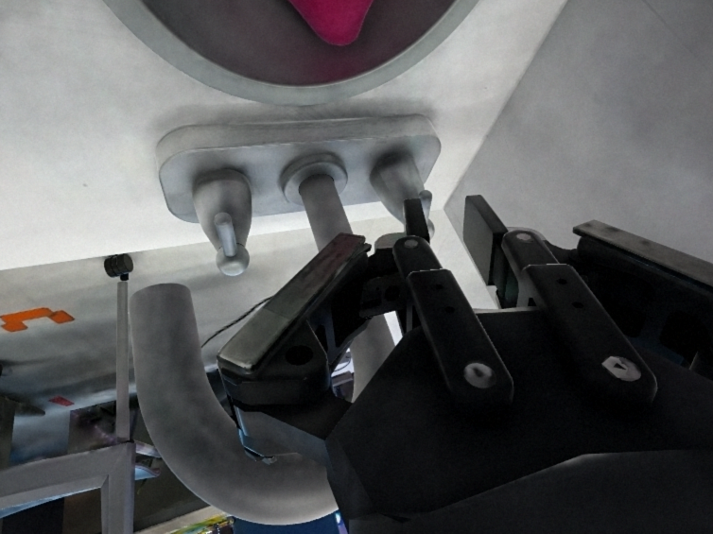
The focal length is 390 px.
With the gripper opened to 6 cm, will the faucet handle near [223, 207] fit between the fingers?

Yes

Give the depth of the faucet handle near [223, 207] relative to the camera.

Approximately 185 mm

